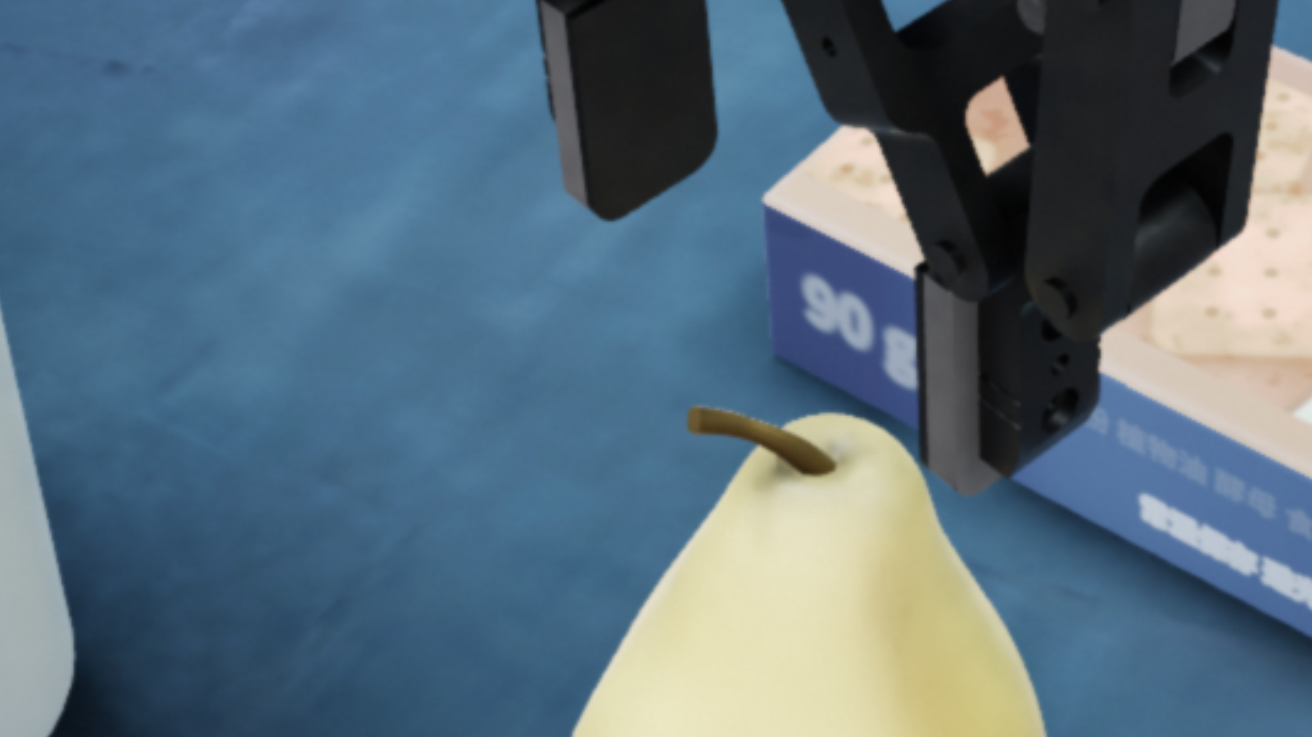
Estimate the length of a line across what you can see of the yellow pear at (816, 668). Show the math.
True span: about 6.1 cm
Endpoints: (609, 668), (1023, 668)
Span in pixels = 1023 - 609 = 414 px
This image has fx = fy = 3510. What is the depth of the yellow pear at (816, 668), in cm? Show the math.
Distance = focal length * true span / span in pixels = 3510 * 6.1 / 414 = 51.7 cm
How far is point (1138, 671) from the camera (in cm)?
58.4
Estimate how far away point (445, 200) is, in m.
0.677
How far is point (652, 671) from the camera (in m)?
0.505
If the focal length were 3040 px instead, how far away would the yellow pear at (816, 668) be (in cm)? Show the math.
Distance = focal length * true span / span in pixels = 3040 * 6.1 / 414 = 44.8 cm
